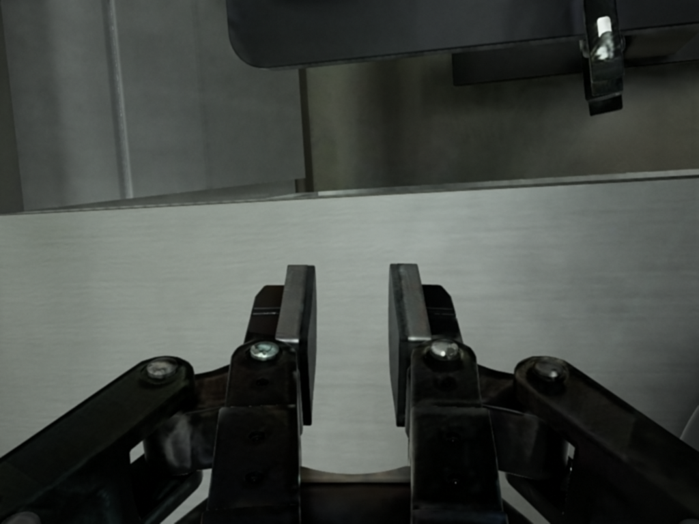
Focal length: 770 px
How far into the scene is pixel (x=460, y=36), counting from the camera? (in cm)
41.7 centimeters.
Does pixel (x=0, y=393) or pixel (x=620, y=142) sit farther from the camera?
Pixel (x=620, y=142).
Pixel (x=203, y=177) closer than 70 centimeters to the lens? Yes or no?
No.
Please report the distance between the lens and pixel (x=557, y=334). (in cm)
46.3 centimeters.
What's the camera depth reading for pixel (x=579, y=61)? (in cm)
119.7 centimeters.
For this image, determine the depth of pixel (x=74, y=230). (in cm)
54.0 centimeters.
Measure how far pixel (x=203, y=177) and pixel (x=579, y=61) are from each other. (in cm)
62.6 centimeters.
